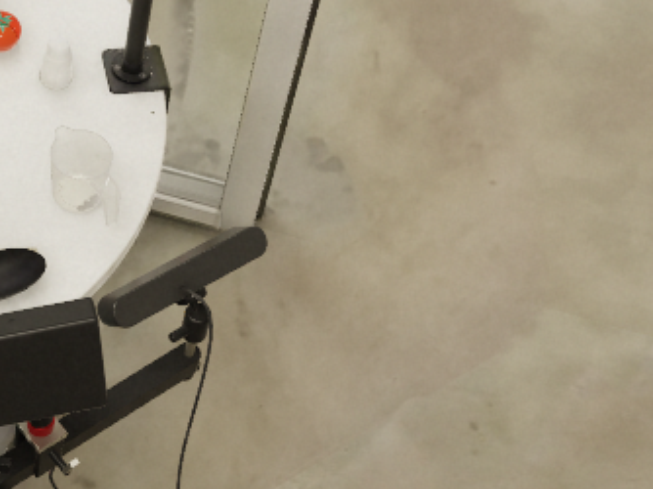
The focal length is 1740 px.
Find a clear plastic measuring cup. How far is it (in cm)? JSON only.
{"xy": [75, 147], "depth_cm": 230.0}
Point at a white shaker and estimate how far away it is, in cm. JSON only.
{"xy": [51, 67], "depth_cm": 237.9}
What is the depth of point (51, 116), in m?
2.389
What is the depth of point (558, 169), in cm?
333.5
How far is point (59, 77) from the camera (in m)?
2.393
